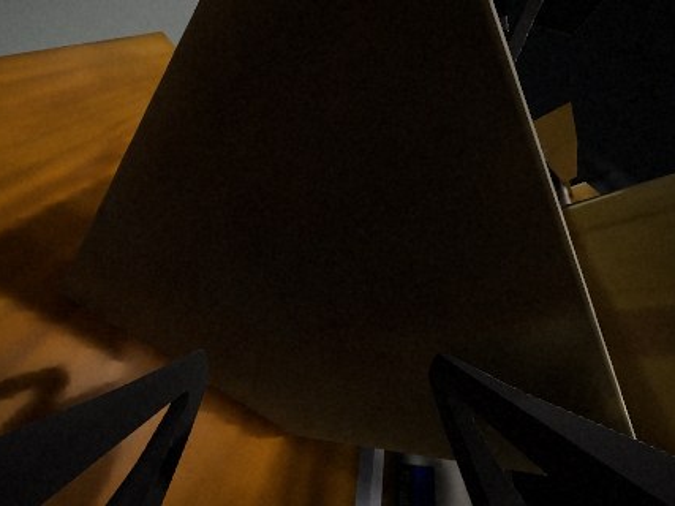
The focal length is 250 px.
In terms of distance to the camera, which is greater: point (x=596, y=307) or point (x=328, y=198)?

point (x=596, y=307)

Depth reading at point (x=377, y=7)? Measure in cm. Just the number.

3.9

Point (x=444, y=396) or point (x=410, y=489), which one's closer?

point (x=444, y=396)

Work out how far point (x=554, y=286) is from point (x=377, y=7). Measure in cm. Just the number.

7.0

How far does point (x=554, y=286) lie from the point of view of this shot? Measure in cm. Just the number.

6.5

From where this photo was taken, how far away is point (x=429, y=487)? Measure in cm. Just the number.

35.5

